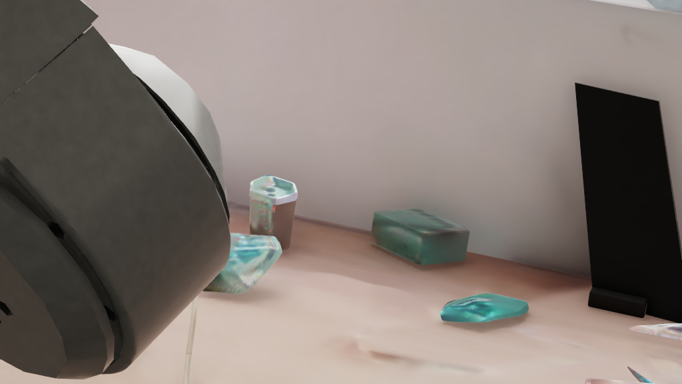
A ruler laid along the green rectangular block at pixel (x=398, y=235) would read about 0.08 m.
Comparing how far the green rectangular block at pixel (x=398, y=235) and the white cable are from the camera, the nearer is the white cable.
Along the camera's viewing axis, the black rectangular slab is 1.34 m out.
